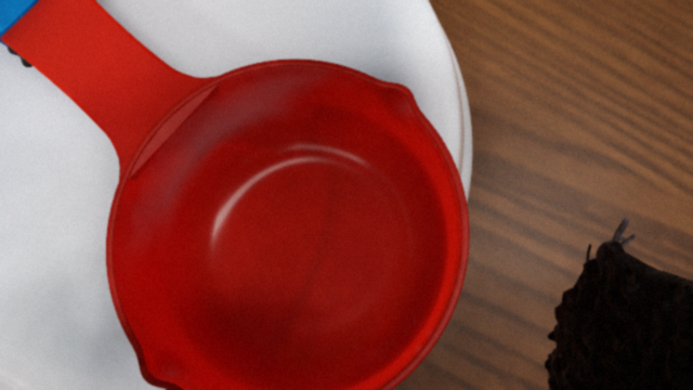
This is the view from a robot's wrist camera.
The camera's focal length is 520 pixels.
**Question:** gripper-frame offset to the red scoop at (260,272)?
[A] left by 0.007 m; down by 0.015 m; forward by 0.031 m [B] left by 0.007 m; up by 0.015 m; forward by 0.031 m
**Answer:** A

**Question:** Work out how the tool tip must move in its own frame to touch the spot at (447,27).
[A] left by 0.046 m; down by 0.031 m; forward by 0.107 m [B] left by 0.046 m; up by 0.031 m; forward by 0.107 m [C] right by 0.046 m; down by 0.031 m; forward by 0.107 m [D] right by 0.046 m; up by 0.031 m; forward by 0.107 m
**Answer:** D

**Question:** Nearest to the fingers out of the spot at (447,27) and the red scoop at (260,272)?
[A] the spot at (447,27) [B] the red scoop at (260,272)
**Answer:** B

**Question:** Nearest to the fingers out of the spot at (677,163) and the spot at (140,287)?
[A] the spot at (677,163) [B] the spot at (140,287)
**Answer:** B

